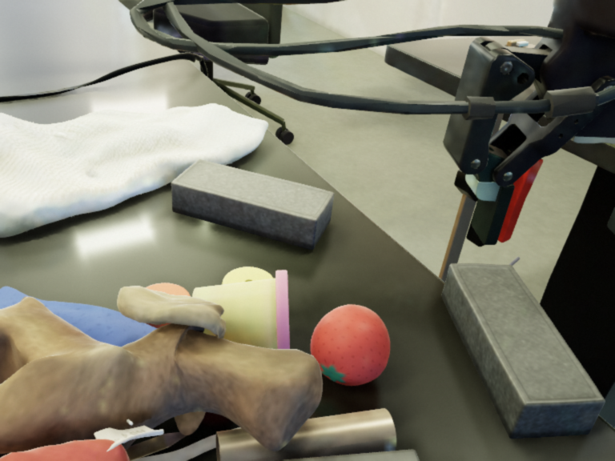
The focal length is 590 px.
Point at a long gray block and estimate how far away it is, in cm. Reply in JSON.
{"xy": [524, 366], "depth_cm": 33.6}
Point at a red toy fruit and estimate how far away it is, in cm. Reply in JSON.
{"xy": [364, 334], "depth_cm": 32.7}
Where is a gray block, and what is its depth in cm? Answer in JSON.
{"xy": [211, 189], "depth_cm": 47.1}
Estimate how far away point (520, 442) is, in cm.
32.7
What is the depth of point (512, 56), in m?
0.25
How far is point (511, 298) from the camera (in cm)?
38.8
